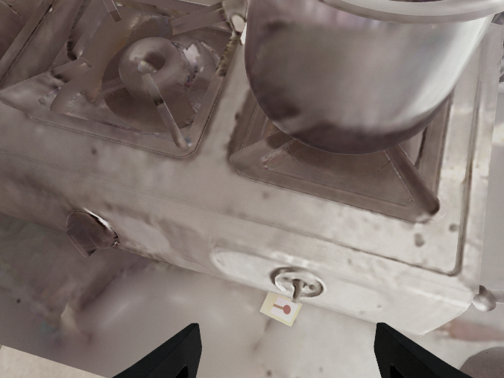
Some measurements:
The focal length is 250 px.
Operator question: how far should I jog the arm left/right and up/down to center on the surface at 216,145?
A) left by 6.8 cm, then down by 6.6 cm B) right by 6.8 cm, then up by 6.6 cm C) right by 6.8 cm, then down by 6.6 cm D) left by 6.8 cm, then up by 6.6 cm
D) left by 6.8 cm, then up by 6.6 cm

Does the end effector need a leftward or rightward shift to align with the gas hose?
A) left B) right
B) right

In image terms, is the surface at 445,26 left of the end effector?
A) No B) Yes
A) No

Which way should you move, and how far in each direction, so you point directly at the surface at 230,26?
A) left by 6.3 cm, then down by 19.7 cm B) right by 6.3 cm, then down by 19.7 cm C) right by 6.3 cm, then up by 19.7 cm D) left by 6.3 cm, then up by 19.7 cm
D) left by 6.3 cm, then up by 19.7 cm

How much farther forward along the gripper's pointing direction is the gas hose than the fingertips?
A) 5.1 cm B) 2.4 cm C) 11.0 cm D) 23.6 cm
C) 11.0 cm

